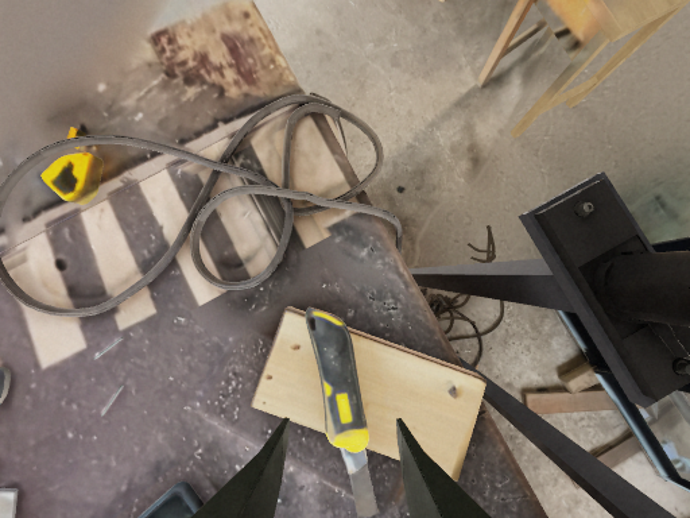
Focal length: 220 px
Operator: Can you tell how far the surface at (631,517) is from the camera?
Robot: 363 mm
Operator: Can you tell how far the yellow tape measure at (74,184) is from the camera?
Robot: 235 mm
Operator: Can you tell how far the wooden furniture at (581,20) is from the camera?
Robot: 744 mm
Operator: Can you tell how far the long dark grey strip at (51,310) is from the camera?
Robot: 237 mm
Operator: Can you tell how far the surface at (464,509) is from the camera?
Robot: 74 mm
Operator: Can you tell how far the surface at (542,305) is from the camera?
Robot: 306 mm
